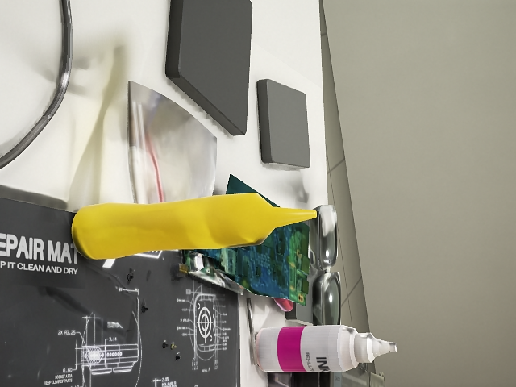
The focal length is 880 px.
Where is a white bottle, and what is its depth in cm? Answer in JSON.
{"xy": [347, 351], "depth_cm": 75.0}
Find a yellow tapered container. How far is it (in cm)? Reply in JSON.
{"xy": [234, 211], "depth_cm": 48.5}
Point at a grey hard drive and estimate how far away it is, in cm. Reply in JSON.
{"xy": [276, 98], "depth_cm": 85.1}
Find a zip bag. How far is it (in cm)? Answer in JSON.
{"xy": [166, 150], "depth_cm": 63.0}
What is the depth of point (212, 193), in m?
0.726
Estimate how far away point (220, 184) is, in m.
0.743
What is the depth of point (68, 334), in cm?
51.6
